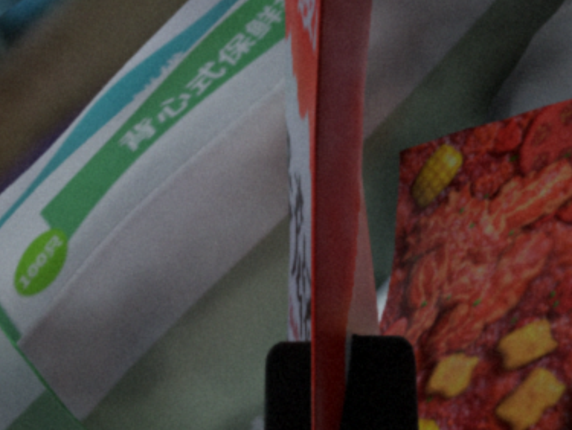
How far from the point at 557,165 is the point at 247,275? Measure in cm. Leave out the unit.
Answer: 11.9
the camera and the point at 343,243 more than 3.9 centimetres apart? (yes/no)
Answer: Yes
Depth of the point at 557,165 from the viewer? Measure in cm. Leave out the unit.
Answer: 40.1
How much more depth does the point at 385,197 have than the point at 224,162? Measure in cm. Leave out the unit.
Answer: 6.6
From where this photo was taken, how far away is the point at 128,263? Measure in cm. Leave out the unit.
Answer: 40.6
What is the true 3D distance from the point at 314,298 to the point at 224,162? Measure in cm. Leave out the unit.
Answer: 32.8
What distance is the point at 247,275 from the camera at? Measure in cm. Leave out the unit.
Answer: 44.7
